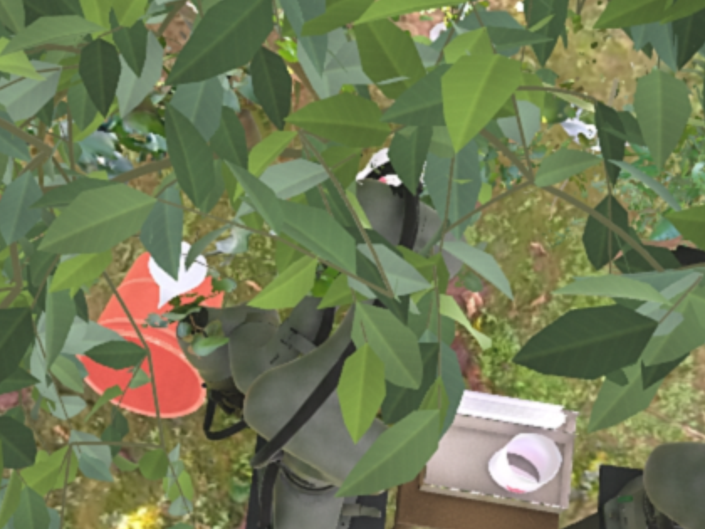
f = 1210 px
i need the depth for the spot at pixel column 504, row 417
In meters, please. Answer in a sentence. Looking through the camera, the spot at pixel column 504, row 417 is about 2.19 m away.
what depth is the spot at pixel column 630, row 513 at
In meters, please. Answer in a sentence. Looking through the camera, the spot at pixel column 630, row 513 is about 2.07 m away.
Tell me which of the spot at pixel column 543, row 502 and the spot at pixel column 328, row 440 sits nearer to the lens. Answer in a sentence. Of the spot at pixel column 543, row 502 and the spot at pixel column 328, row 440, the one in front from the camera's view is the spot at pixel column 328, row 440.
Give me the range from the camera to the spot at pixel column 415, row 508. In meters, please. Answer in a sentence. The spot at pixel column 415, row 508 sits 2.23 m from the camera.
